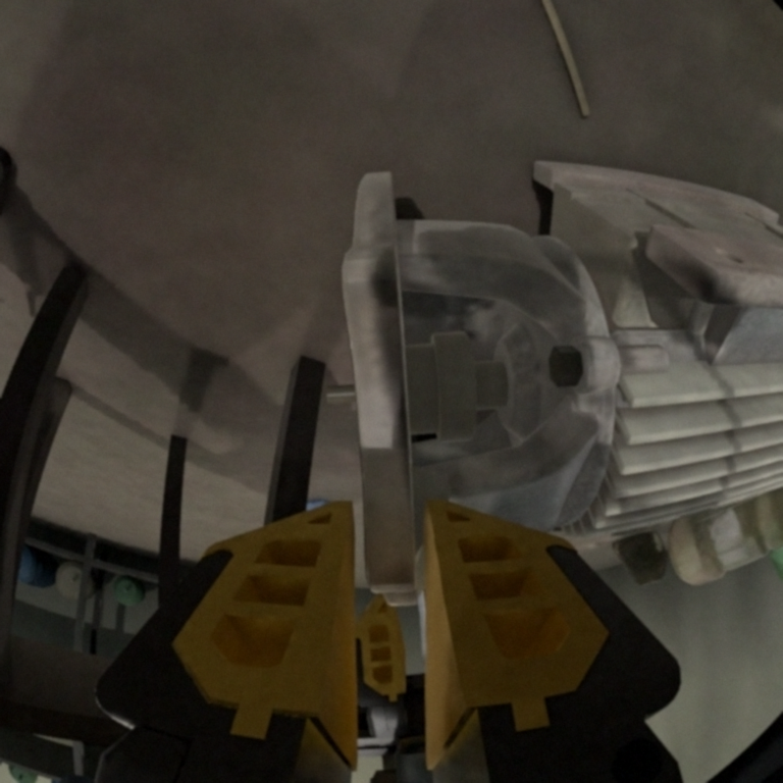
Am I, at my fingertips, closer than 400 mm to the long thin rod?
yes
